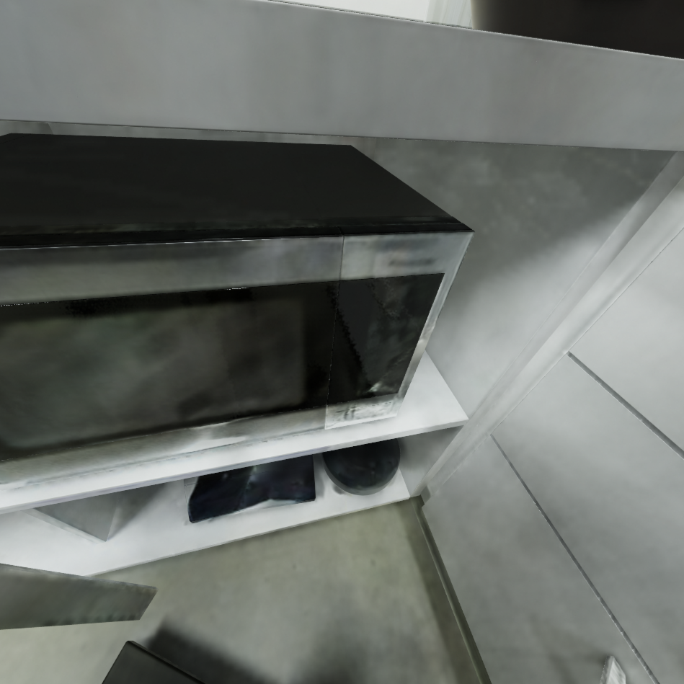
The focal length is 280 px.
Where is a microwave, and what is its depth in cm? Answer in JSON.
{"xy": [32, 316], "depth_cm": 19.8}
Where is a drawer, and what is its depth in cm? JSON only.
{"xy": [526, 643], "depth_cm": 41.7}
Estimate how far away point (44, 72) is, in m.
0.098
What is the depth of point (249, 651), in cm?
58.5
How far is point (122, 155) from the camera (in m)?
0.347
